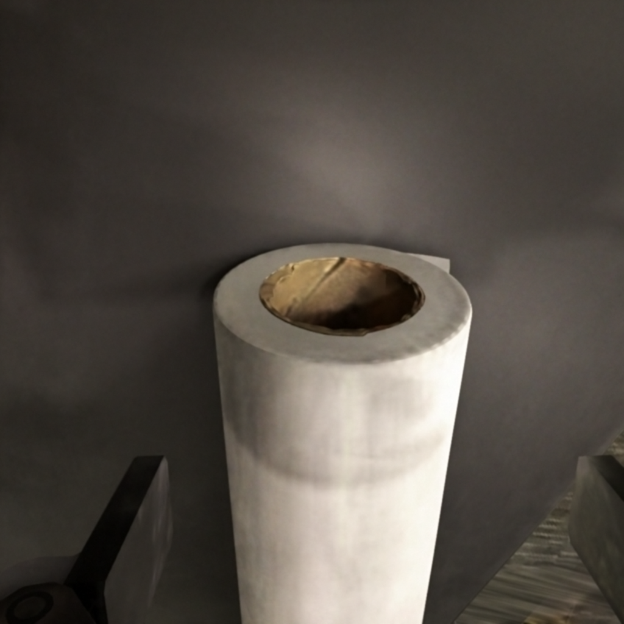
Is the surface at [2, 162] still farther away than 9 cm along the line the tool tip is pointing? No
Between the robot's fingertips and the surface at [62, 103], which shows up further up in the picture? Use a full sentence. The surface at [62, 103] is further up in the picture.
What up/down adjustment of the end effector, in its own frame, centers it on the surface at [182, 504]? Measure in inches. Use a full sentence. The TCP, moving up or down in the gripper's own frame to center on the surface at [182, 504], needs to go 2.6 in down.
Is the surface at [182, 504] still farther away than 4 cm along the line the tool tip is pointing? Yes
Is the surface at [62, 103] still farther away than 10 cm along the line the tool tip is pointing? No
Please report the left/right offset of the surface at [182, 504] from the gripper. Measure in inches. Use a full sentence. The left-right offset of the surface at [182, 504] with respect to the end effector is 2.5 in left.
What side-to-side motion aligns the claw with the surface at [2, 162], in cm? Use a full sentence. The TCP must translate sideways to align with the surface at [2, 162], by 9.7 cm left.
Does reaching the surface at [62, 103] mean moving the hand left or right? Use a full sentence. In the photo, the surface at [62, 103] is found to the left of the gripper.
